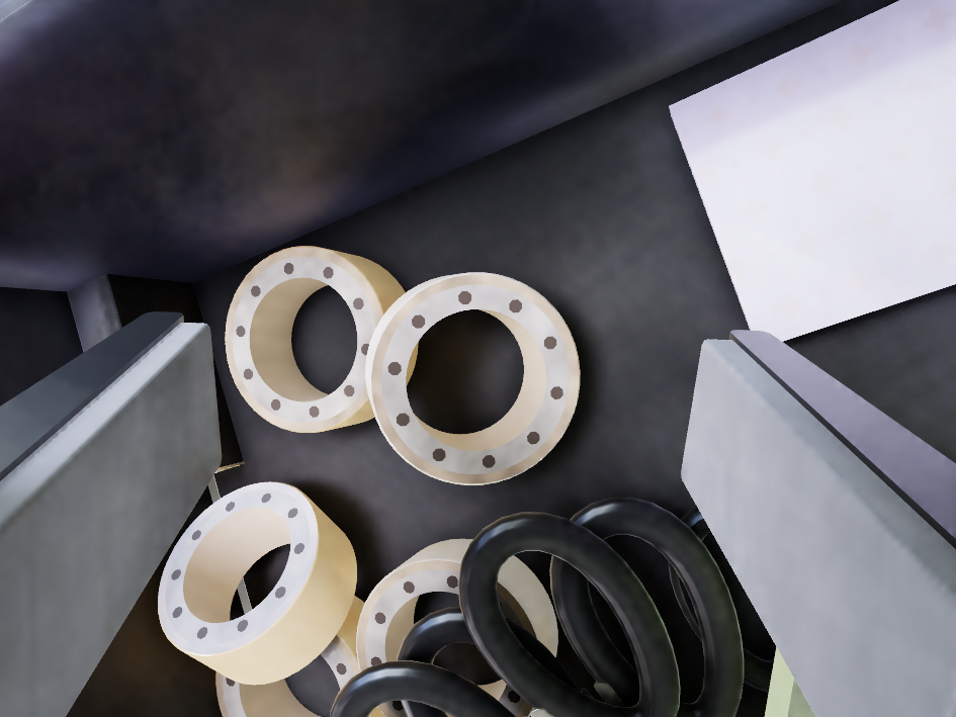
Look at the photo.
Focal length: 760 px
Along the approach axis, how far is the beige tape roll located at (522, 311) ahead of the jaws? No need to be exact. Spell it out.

two inches

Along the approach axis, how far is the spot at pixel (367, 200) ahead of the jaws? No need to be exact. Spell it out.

four inches

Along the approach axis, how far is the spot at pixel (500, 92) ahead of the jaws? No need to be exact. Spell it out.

three inches

